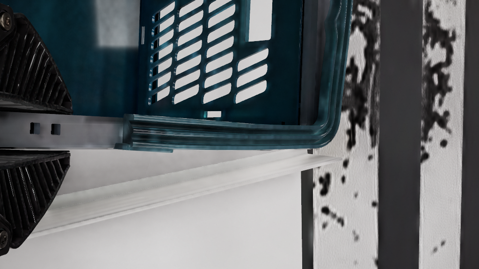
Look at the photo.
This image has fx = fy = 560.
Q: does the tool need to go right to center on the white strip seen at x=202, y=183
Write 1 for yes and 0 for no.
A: 1
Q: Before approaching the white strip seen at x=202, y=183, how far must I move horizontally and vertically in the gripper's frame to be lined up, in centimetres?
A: right by 1.2 and down by 3.8
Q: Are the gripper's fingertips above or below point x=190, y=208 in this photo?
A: above
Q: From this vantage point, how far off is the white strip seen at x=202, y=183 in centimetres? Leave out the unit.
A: 46.2
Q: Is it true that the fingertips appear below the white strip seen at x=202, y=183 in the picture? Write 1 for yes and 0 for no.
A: 0
